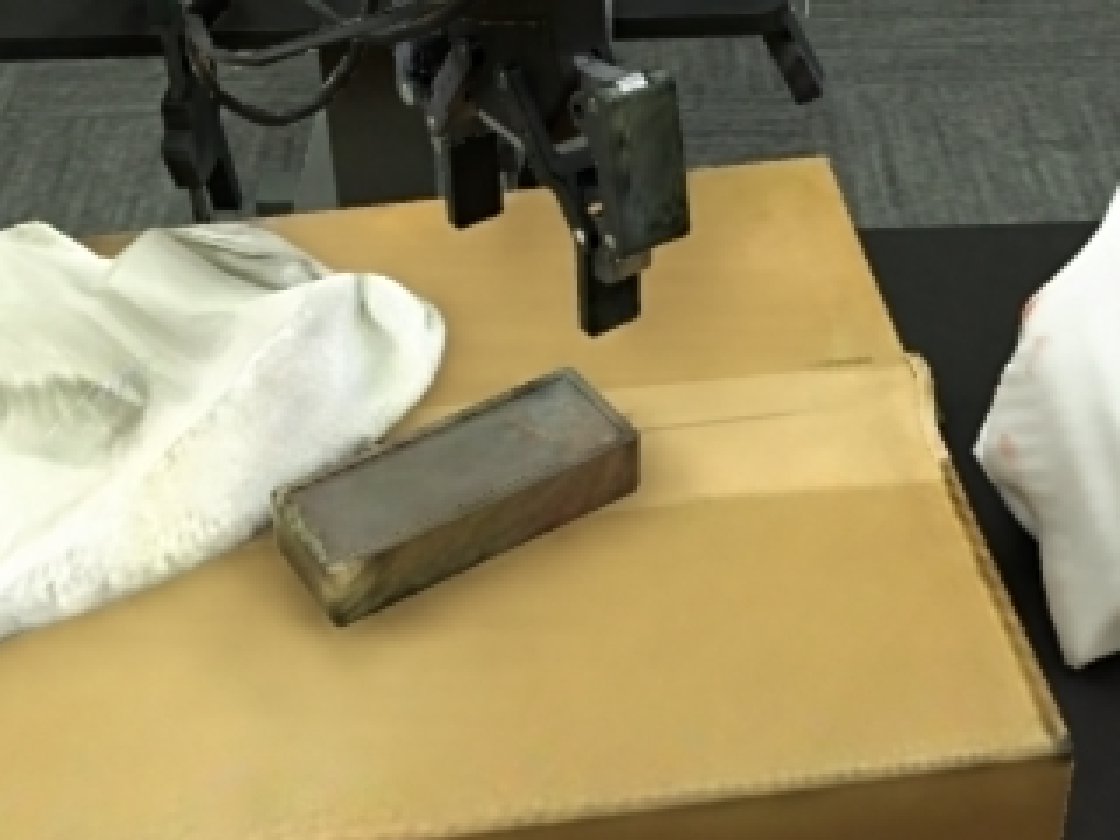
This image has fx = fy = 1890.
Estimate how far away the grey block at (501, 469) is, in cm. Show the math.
Physical span ≈ 13.5 cm
Endpoints: (290, 566), (622, 414)
Apparent span = sqrt((622 - 290)^2 + (566 - 414)^2) = 365 px
Depth = focal length * physical span / apparent span = 1890 * 13.5 / 365 = 69.9 cm
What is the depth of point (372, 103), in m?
1.427
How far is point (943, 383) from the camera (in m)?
1.177
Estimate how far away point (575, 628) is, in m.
0.669
